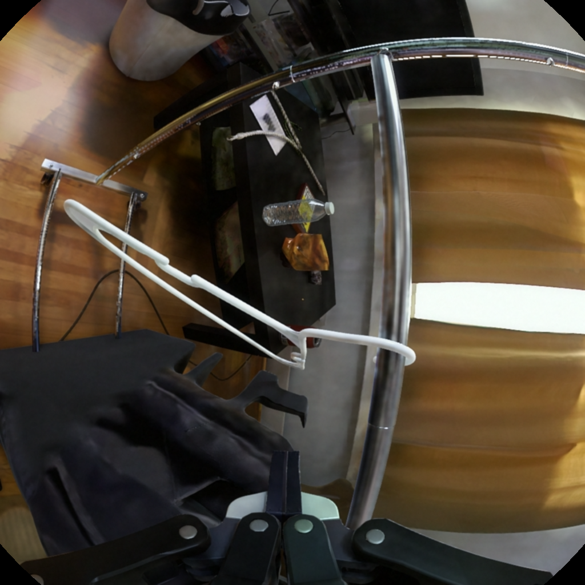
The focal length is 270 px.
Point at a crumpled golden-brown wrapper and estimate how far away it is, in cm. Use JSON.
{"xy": [308, 248], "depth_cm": 78.1}
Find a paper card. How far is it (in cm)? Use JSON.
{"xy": [264, 105], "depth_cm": 66.0}
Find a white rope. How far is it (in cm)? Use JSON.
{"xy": [239, 135], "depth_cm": 56.8}
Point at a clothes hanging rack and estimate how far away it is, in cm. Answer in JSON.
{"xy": [354, 58], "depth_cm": 21.7}
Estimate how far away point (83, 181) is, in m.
0.534
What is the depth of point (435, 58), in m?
0.745
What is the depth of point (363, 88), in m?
1.064
